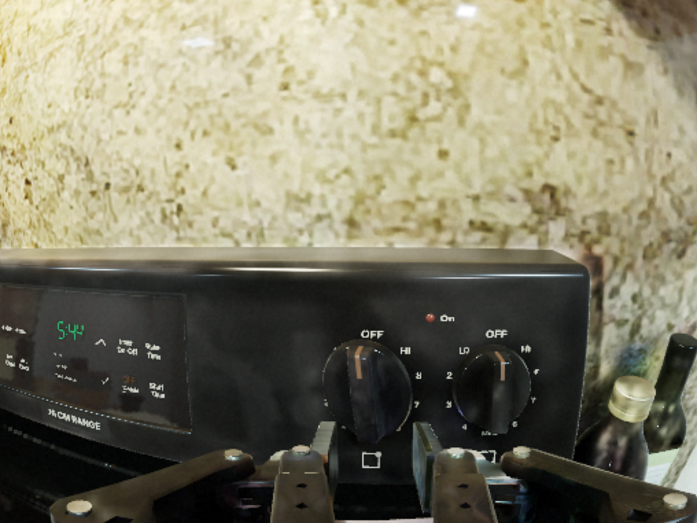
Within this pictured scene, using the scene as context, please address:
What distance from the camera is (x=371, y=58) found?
10.30 inches

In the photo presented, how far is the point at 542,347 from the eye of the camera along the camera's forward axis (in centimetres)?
21.6

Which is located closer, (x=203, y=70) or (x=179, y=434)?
(x=179, y=434)

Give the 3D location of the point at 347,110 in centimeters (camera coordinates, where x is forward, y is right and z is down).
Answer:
(27.4, -0.1, -10.9)

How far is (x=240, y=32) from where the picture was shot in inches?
10.37

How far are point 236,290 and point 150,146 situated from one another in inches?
6.36

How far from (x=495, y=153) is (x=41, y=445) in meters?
0.518

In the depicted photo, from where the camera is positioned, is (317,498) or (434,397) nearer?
(317,498)

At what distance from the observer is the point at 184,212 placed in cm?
30.9

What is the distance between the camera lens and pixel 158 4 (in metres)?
0.260

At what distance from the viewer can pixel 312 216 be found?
0.300m

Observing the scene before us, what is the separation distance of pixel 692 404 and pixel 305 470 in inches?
18.71

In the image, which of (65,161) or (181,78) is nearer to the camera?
(181,78)

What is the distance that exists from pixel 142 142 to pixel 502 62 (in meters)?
0.293

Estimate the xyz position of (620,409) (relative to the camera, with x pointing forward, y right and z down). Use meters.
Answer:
(0.221, 0.190, 0.105)

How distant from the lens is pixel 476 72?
256 mm

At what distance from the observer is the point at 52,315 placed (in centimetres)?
25.4
